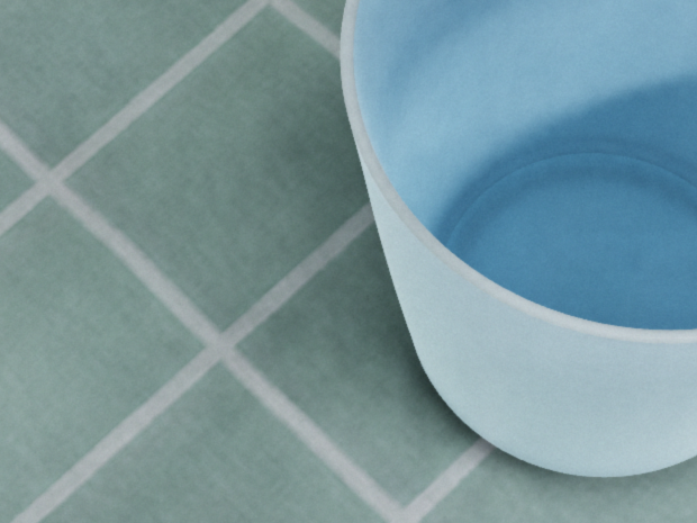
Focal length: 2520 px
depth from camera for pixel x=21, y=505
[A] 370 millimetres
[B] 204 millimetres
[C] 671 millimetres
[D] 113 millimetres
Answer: A
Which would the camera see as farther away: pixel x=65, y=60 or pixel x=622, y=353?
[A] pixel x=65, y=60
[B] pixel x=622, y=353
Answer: A
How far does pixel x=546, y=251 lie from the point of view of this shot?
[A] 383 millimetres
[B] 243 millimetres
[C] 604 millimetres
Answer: A
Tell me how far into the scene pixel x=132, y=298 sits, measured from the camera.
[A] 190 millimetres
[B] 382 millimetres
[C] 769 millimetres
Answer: B
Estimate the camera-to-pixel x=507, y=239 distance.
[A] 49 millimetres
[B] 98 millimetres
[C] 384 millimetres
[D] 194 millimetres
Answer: C
